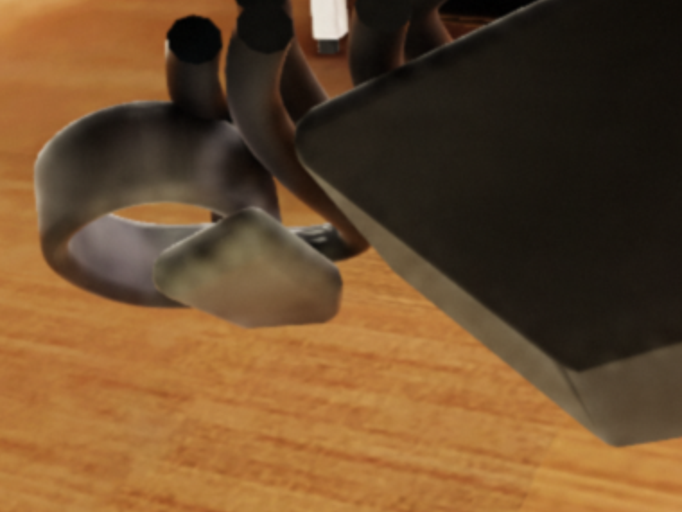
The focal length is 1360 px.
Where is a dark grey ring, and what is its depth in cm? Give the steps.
Location: (212, 175)
Endpoints: (34, 179), (292, 232)
Apparent size = sqrt((292 - 34)^2 + (232 - 179)^2) = 263 px
Real size ≈ 4.1 cm
Depth = focal length * real size / apparent size = 1360 * 4.1 / 263 = 21.2 cm
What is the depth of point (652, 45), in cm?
15.6
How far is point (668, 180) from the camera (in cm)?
15.5
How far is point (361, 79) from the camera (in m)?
0.197
